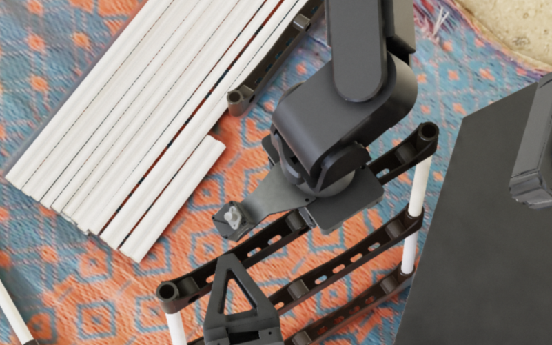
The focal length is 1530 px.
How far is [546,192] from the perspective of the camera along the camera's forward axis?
96.2 cm

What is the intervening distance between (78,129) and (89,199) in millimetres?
94

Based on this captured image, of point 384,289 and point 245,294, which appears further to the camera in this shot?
point 384,289

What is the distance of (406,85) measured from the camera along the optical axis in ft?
4.003

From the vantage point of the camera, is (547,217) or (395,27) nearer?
(395,27)

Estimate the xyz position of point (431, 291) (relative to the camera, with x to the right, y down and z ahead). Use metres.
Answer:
(0.155, 0.118, 1.523)

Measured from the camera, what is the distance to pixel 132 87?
187.6cm

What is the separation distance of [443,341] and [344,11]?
0.431 m

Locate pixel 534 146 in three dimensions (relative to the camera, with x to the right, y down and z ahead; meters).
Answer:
(0.165, -0.017, 0.981)

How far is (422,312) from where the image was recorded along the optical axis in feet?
4.972

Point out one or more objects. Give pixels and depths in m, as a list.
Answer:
- short white rod [204,167]: 1.830 m
- black crossbar [423,149]: 1.407 m
- long white rod [74,112]: 1.866 m

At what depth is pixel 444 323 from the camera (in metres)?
1.510

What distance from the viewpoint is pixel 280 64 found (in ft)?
6.196

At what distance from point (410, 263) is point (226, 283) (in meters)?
0.376

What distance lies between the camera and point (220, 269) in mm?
1371

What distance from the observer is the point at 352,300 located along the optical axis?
1.756 metres

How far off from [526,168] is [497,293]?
1.833 feet

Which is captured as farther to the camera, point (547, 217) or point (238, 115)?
point (238, 115)
